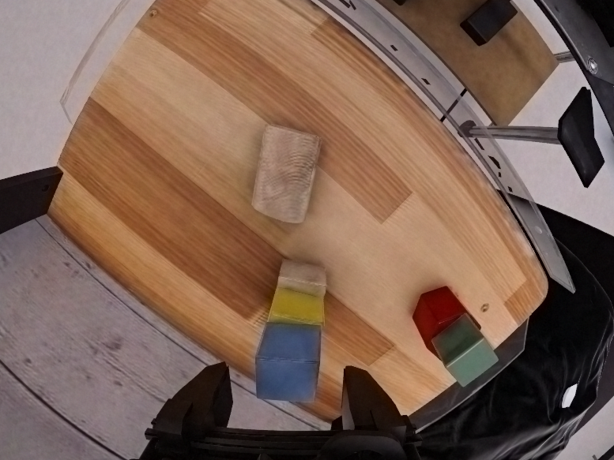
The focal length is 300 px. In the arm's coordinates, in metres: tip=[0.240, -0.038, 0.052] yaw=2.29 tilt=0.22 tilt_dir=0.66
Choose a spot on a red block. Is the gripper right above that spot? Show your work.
Red block: pixel (438, 308)
Where the gripper would land: (288, 350)
Gap right in the image ≈ 0.100 m
Gap up in the image ≈ 0.006 m
Image right, in the arm's axes = (cos(yaw), sin(yaw)) = (cos(2.29), sin(2.29)) = (-0.659, 0.752)
Image up, in the arm's axes = (-sin(yaw), cos(yaw)) = (-0.752, -0.659)
Move = gap right · image right + gap up · image up = 0.100 · (-0.659, 0.752) + 0.006 · (-0.752, -0.659) = (-0.070, 0.071) m
Goal = tip + move = (0.240, -0.038) + (-0.070, 0.071) = (0.170, 0.033) m
Length of the move = √((-0.070)² + 0.071²) = 0.100 m
Lined up (within 0.02 m)? 0.100 ≥ 0.02, so no
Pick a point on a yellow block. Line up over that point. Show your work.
Yellow block: pixel (291, 302)
Where the gripper would land: (288, 350)
Gap right in the image ≈ 0.001 m
Gap up in the image ≈ 0.023 m
Image right, in the arm's axes = (cos(yaw), sin(yaw)) = (cos(2.29), sin(2.29)) = (-0.659, 0.752)
Image up, in the arm's axes = (-sin(yaw), cos(yaw)) = (-0.752, -0.659)
Move = gap right · image right + gap up · image up = 0.001 · (-0.659, 0.752) + 0.023 · (-0.752, -0.659) = (-0.018, -0.014) m
Goal = tip + move = (0.240, -0.038) + (-0.018, -0.014) = (0.222, -0.052) m
Length of the move = √((-0.018)² + (-0.014)²) = 0.023 m
Lined up before the move (within 0.02 m)? 0.023 ≥ 0.02, so no
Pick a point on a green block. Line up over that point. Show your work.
Green block: pixel (466, 355)
Where the gripper would land: (288, 350)
Gap right in the image ≈ 0.104 m
Gap up in the image ≈ -0.002 m
Image right, in the arm's axes = (cos(yaw), sin(yaw)) = (cos(2.29), sin(2.29)) = (-0.659, 0.752)
Image up, in the arm's axes = (-sin(yaw), cos(yaw)) = (-0.752, -0.659)
Move = gap right · image right + gap up · image up = 0.104 · (-0.659, 0.752) + (-0.002) · (-0.752, -0.659) = (-0.067, 0.080) m
Goal = tip + move = (0.240, -0.038) + (-0.067, 0.080) = (0.173, 0.042) m
Length of the move = √((-0.067)² + 0.080²) = 0.104 m
Lined up before the move (within 0.02 m)? 0.104 ≥ 0.02, so no
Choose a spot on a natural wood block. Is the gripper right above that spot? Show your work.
Natural wood block: pixel (280, 192)
Where the gripper would land: (288, 350)
Gap right in the image ≈ -0.005 m
Gap up in the image ≈ 0.081 m
Image right, in the arm's axes = (cos(yaw), sin(yaw)) = (cos(2.29), sin(2.29)) = (-0.659, 0.752)
Image up, in the arm's axes = (-sin(yaw), cos(yaw)) = (-0.752, -0.659)
Move = gap right · image right + gap up · image up = -0.005 · (-0.659, 0.752) + 0.081 · (-0.752, -0.659) = (-0.058, -0.057) m
Goal = tip + move = (0.240, -0.038) + (-0.058, -0.057) = (0.182, -0.095) m
Length of the move = √((-0.058)² + (-0.057)²) = 0.081 m
Lined up (within 0.02 m)? 0.081 ≥ 0.02, so no
